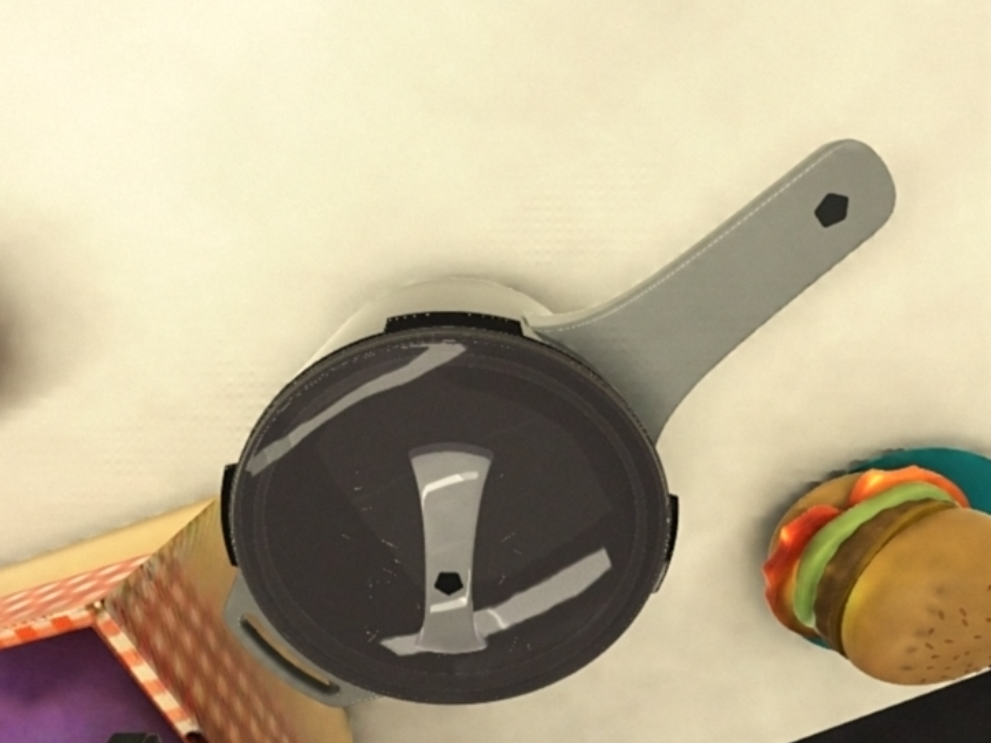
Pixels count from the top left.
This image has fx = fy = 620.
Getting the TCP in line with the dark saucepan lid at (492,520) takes 1.1cm to the right and 1.2cm up.
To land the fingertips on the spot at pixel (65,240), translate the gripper 13.2cm to the left, 6.5cm up and 14.1cm forward.
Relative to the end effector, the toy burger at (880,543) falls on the right.
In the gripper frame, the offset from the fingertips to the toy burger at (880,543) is 14.2cm to the right, 2.6cm down and 9.4cm forward.
